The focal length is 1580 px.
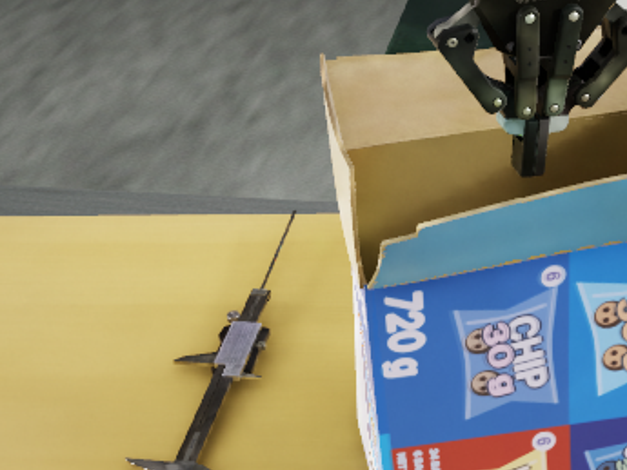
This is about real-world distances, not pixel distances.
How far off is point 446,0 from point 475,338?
915mm

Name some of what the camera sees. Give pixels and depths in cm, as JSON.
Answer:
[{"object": "grey metal caliper", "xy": [240, 356], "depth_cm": 122.8}]

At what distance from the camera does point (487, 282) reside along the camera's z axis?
906 millimetres

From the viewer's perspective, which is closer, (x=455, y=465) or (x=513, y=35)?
(x=513, y=35)

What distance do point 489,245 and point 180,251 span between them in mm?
585

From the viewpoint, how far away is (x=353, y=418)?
3.836 ft

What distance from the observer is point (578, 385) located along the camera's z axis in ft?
3.13

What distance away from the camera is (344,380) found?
121.3 centimetres

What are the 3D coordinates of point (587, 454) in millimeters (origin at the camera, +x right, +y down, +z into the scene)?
(170, 137, 981)

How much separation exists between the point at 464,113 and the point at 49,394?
0.41 meters

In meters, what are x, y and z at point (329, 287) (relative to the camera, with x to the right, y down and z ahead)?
(0.014, 0.045, 1.333)

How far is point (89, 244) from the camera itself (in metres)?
1.43

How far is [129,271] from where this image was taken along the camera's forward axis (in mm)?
1384

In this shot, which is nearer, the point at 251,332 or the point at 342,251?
the point at 251,332

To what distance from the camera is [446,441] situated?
96.3 cm

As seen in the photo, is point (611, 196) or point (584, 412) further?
point (584, 412)

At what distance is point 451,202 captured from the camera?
42.08 inches

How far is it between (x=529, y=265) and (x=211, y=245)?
1.802 feet
